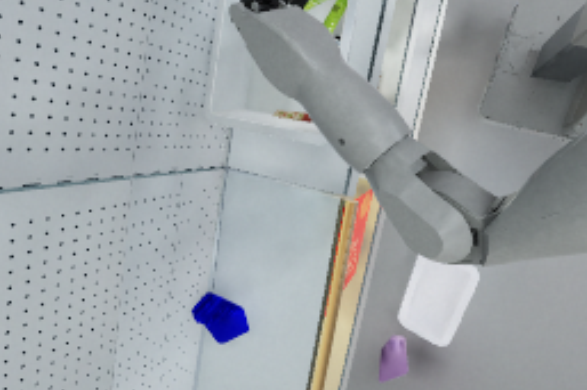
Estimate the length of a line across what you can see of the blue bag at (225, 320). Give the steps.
Actual size ≈ 15.2 cm
Opposite edges: (201, 298), (242, 335)
Apparent size = √((242 − 201)² + (335 − 298)²) = 55 px
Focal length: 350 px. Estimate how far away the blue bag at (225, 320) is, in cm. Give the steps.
Depth = focal length × actual size / apparent size = 350 × 15.2 / 55 = 96.7 cm
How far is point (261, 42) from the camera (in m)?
0.53
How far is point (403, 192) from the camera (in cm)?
45.2
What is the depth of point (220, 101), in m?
0.86
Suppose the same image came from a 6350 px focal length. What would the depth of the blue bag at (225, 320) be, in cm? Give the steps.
Depth = focal length × actual size / apparent size = 6350 × 15.2 / 55 = 1754.9 cm
